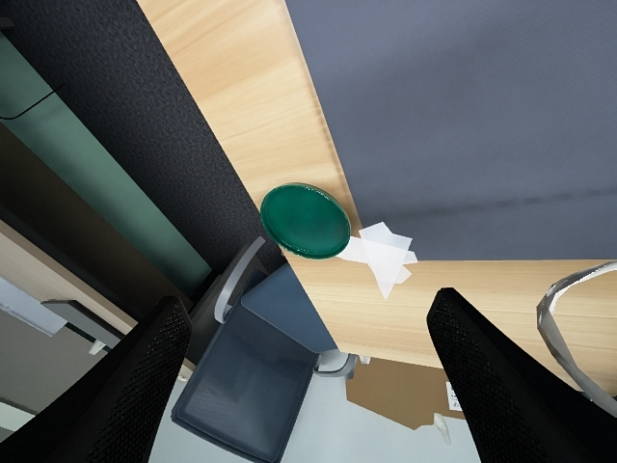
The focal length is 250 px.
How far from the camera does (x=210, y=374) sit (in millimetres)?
947

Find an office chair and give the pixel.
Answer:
(219, 395)

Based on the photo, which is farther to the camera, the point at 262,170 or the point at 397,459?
the point at 397,459

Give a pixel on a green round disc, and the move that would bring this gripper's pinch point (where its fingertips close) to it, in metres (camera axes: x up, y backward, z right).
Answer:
(327, 233), offset (0.028, -0.133, 0.017)

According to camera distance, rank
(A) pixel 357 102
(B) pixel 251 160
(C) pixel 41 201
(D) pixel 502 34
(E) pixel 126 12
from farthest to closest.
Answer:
(C) pixel 41 201 → (E) pixel 126 12 → (B) pixel 251 160 → (A) pixel 357 102 → (D) pixel 502 34

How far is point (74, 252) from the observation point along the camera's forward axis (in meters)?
1.173

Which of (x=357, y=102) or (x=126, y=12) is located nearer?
(x=357, y=102)

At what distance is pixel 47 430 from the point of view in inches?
2.21

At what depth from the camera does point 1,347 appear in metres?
0.976

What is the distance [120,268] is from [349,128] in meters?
1.557

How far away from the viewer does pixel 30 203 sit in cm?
106.7

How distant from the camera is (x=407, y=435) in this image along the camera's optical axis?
95.1 centimetres

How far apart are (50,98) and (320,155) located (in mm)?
1722

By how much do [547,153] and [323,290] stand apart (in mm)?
233

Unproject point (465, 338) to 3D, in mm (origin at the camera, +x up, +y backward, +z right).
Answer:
(-35, -82, 51)

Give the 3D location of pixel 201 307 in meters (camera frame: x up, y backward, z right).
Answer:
(-0.360, -1.201, -0.511)

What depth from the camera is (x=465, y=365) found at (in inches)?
3.30

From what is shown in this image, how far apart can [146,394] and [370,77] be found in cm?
17.7

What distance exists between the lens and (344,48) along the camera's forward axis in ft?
0.462
